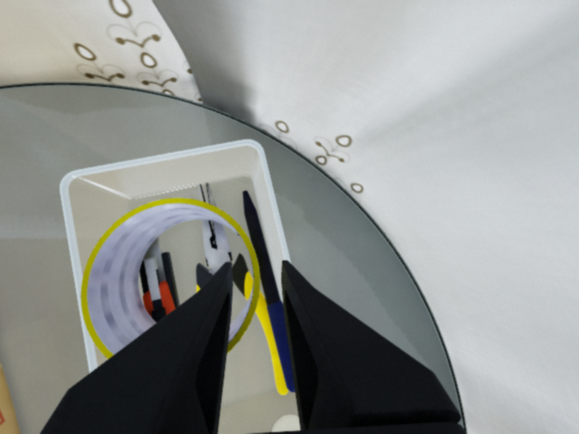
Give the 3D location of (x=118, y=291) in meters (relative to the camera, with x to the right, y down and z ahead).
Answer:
(-0.099, 0.043, 0.116)

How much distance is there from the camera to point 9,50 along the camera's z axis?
0.130m

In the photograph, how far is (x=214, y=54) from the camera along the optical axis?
10.9 centimetres

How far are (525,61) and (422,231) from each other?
0.109 metres

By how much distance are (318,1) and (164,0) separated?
5.6 cm

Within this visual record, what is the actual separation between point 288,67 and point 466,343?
0.226m

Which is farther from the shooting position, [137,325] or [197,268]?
[197,268]

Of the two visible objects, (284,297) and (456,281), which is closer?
(284,297)

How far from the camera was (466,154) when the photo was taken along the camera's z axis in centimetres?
9.5

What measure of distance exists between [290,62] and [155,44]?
0.127m

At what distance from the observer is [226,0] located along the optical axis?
2.65 inches

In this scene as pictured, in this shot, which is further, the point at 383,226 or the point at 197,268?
the point at 383,226

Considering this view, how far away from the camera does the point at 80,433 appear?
31mm

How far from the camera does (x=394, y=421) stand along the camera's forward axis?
4.1cm

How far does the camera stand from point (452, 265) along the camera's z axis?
15.8 cm

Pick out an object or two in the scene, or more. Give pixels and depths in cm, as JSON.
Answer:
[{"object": "yellow tape roll", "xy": [118, 253], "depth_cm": 11.2}, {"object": "orange-handled cutter", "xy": [152, 278], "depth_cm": 14.0}]

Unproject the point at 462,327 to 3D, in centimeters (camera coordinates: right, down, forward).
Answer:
(12.6, 8.3, 18.0)

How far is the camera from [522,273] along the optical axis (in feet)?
0.384
